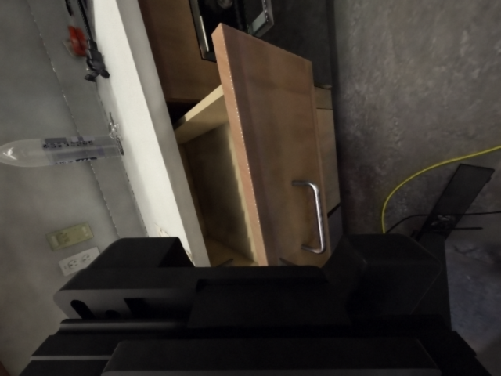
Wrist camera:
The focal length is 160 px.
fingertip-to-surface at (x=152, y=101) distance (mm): 285
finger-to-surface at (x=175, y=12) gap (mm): 441
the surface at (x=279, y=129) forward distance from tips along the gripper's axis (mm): 115
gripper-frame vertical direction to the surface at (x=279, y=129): up
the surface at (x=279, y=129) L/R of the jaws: right
